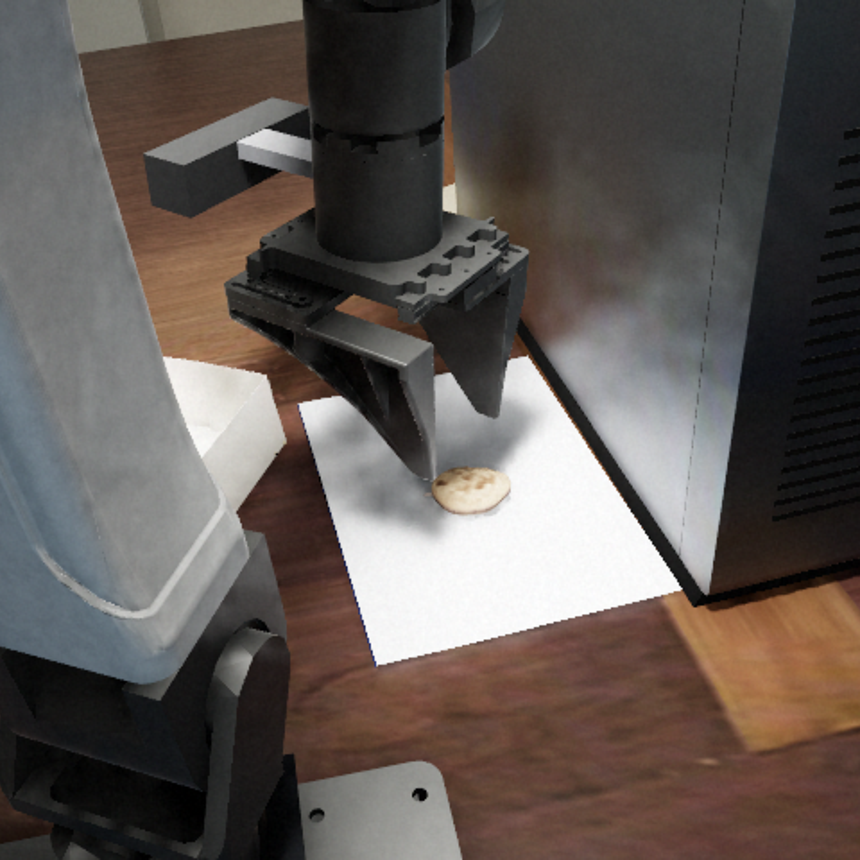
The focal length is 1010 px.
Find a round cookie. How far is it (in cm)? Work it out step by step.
Position in the image: (481, 490)
Edge pixels: (432, 490), (510, 490)
Apparent span = 510 − 432 = 78 px
True span ≈ 4.1 cm
Depth = focal length × true span ÷ apparent span = 1010 × 4.1 ÷ 78 = 53.1 cm
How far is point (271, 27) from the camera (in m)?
1.273
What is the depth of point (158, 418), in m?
0.258
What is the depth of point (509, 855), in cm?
38.1
